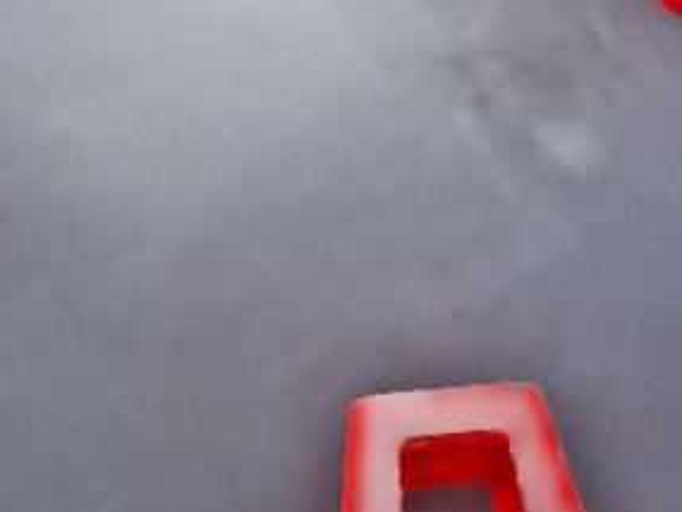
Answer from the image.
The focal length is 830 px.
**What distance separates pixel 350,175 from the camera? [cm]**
16.5 centimeters

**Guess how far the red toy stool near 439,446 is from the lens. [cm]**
13.9 centimeters

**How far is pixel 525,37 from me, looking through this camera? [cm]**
17.5 centimeters

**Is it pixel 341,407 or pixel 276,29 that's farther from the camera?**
pixel 276,29

